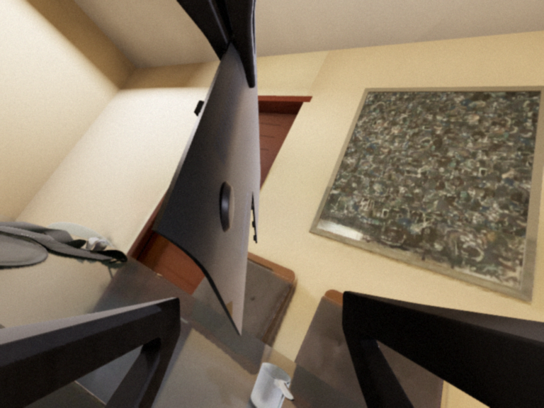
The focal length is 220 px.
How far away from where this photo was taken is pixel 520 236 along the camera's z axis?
844mm

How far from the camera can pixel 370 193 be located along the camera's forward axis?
1.12 m

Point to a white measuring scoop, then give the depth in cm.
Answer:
(266, 382), 32.6 cm

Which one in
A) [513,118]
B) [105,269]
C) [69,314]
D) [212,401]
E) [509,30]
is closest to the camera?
[212,401]

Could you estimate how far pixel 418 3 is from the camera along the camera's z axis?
4.199 ft

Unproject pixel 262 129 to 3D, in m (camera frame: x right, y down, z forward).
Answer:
(-0.077, -0.604, 1.815)

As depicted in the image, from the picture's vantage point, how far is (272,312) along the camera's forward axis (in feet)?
3.03

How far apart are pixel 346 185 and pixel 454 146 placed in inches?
20.43

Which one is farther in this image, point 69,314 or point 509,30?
point 509,30

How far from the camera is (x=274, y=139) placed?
67.65 inches

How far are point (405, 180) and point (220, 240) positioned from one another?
122.7 cm

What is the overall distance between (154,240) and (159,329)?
74.21 inches

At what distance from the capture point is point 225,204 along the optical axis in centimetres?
6.3

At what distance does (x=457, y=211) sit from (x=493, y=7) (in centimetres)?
114.3

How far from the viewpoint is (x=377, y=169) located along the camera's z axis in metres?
1.16

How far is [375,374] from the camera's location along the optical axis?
60 mm

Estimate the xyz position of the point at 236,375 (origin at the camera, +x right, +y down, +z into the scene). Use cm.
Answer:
(-6.1, 29.3, 38.2)

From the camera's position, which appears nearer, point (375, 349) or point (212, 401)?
point (375, 349)
